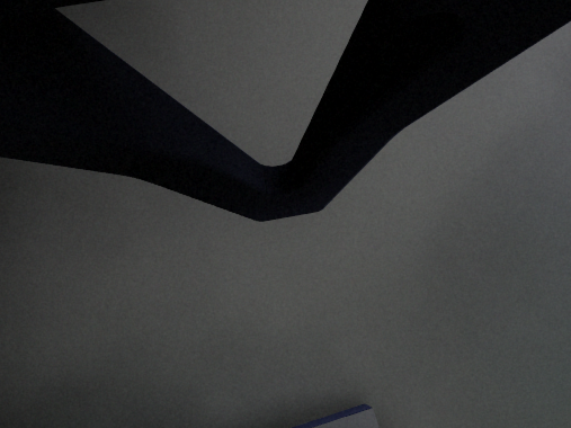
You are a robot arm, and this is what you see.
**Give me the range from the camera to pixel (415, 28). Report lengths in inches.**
Around 1.6 in.

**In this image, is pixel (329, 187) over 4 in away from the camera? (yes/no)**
No.

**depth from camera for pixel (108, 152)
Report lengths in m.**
Around 0.049 m.

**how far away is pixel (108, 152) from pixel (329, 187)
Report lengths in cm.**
Around 3.8 cm.

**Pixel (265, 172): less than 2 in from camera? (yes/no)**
No.

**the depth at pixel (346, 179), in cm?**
Around 7.4 cm.

